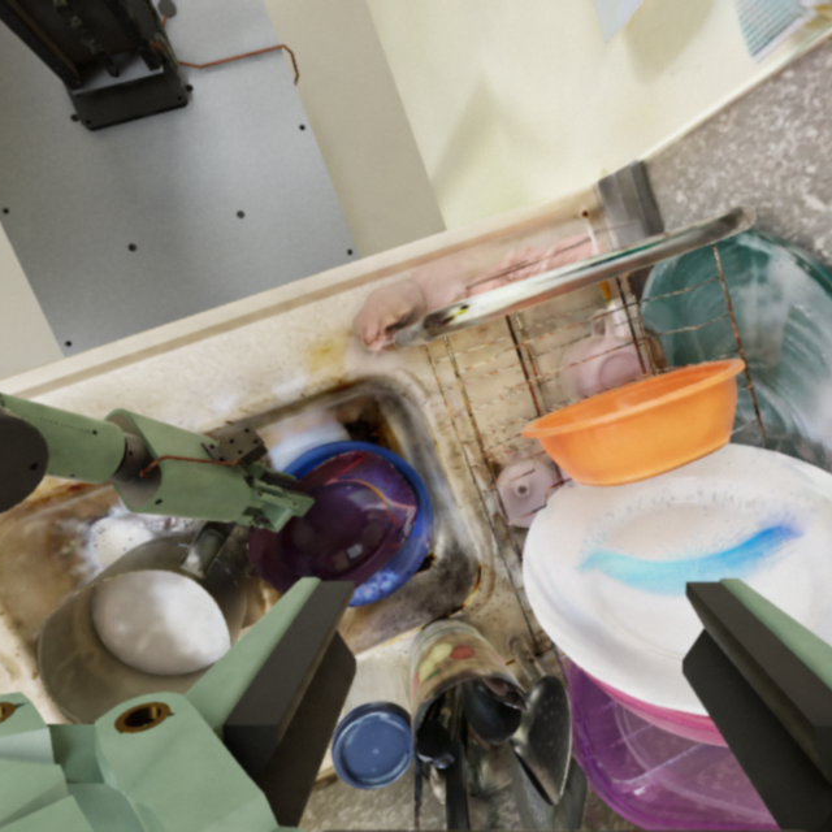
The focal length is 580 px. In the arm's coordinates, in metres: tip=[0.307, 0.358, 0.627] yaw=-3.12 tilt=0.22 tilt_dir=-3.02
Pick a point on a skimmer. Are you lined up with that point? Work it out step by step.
Skimmer: pixel (546, 718)
Spot straight below the gripper: (378, 407)
Gap right in the image ~ 0.117 m
Gap up in the image ~ -0.238 m
Image right, in the arm's axes = (cos(yaw), sin(yaw)) = (cos(-3.12), sin(-3.12)) = (-1.000, -0.022)
Image up, in the arm's axes = (-sin(yaw), cos(yaw)) = (0.022, -1.000)
Move = gap right * image right + gap up * image up = 0.117 * (-1.000, -0.022) + (-0.238) * (0.022, -1.000) = (-0.122, 0.235) m
Target = tip + move = (0.307, 0.358) + (-0.122, 0.235) = (0.185, 0.593) m
Distance to move = sqrt((-0.122)**2 + 0.235**2) = 0.265 m
Lined up (within 0.02 m)? 0.265 >= 0.02, so no
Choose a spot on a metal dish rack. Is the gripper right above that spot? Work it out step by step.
Metal dish rack: pixel (428, 326)
Spot straight below the gripper: (378, 407)
Gap right in the image ~ 0.016 m
Gap up in the image ~ 0.081 m
Image right, in the arm's axes = (cos(yaw), sin(yaw)) = (cos(-3.12), sin(-3.12)) = (-1.000, -0.022)
Image up, in the arm's axes = (-sin(yaw), cos(yaw)) = (0.022, -1.000)
Move = gap right * image right + gap up * image up = 0.016 * (-1.000, -0.022) + 0.081 * (0.022, -1.000) = (-0.014, -0.081) m
Target = tip + move = (0.307, 0.358) + (-0.014, -0.081) = (0.293, 0.277) m
Distance to move = sqrt((-0.014)**2 + (-0.081)**2) = 0.082 m
Lined up (within 0.02 m)? 0.082 >= 0.02, so no
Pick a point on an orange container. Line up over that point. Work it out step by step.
Orange container: pixel (611, 434)
Spot straight below the gripper: (378, 407)
Gap right in the image ~ 0.122 m
Gap up in the image ~ 0.012 m, after correcting for the viewing angle (in raw pixels, the point is below the landing spot)
Image right, in the arm's axes = (cos(yaw), sin(yaw)) = (cos(-3.12), sin(-3.12)) = (-1.000, -0.022)
Image up, in the arm's axes = (-sin(yaw), cos(yaw)) = (0.022, -1.000)
Move = gap right * image right + gap up * image up = 0.122 * (-1.000, -0.022) + 0.012 * (0.022, -1.000) = (-0.122, -0.015) m
Target = tip + move = (0.307, 0.358) + (-0.122, -0.015) = (0.185, 0.343) m
Distance to move = sqrt((-0.122)**2 + (-0.015)**2) = 0.123 m
Lined up already (within 0.02 m)? 0.123 >= 0.02, so no
